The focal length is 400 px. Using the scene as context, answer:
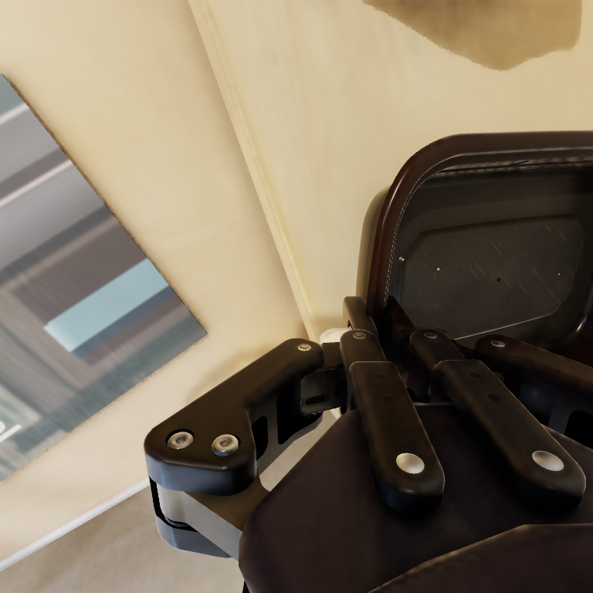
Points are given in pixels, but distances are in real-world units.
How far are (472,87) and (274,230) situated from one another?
0.448 feet

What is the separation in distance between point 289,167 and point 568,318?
21.7 centimetres

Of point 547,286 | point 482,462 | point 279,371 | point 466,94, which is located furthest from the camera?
point 547,286

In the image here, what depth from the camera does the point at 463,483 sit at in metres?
0.073

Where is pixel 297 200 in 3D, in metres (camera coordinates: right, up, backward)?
(0.001, 0.049, -0.201)

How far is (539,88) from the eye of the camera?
239 millimetres

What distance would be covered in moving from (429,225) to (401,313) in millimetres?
68

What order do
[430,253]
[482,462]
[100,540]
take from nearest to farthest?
[482,462] < [430,253] < [100,540]

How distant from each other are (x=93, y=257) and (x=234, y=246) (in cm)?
7.4

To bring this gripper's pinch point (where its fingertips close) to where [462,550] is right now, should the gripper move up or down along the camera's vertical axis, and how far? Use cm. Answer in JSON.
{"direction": "down", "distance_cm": 1.8}

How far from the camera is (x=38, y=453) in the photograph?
223 millimetres

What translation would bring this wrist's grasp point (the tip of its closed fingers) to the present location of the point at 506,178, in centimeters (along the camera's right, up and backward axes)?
(7.8, 6.9, -3.4)

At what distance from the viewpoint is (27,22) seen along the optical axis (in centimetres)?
16.4

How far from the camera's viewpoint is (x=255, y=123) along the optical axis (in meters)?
0.180

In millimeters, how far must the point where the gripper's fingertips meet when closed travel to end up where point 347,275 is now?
61

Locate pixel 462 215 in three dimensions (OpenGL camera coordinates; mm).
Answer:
(84, 41, -200)

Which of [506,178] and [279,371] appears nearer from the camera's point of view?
[279,371]

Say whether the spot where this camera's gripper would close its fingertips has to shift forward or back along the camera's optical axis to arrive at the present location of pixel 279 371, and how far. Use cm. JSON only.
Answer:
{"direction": "back", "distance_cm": 6.5}

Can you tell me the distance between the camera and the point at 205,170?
0.697ft

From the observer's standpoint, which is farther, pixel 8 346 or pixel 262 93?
pixel 8 346

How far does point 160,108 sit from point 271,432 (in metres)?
0.167

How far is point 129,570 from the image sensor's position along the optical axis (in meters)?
0.326

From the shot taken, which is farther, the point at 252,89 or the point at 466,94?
the point at 466,94

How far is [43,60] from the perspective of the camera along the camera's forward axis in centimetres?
17.0

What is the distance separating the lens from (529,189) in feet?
0.703

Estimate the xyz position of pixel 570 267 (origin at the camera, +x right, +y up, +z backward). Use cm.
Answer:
(17.1, 1.8, -24.7)

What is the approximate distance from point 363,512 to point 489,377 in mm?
47
